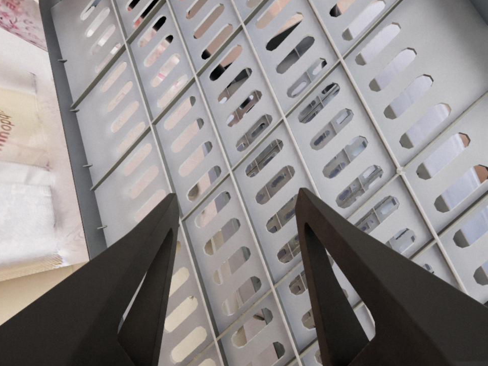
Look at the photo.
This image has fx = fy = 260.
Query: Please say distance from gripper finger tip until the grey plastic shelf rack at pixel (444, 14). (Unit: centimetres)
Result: 14.9
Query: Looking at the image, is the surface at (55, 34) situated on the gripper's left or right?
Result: left
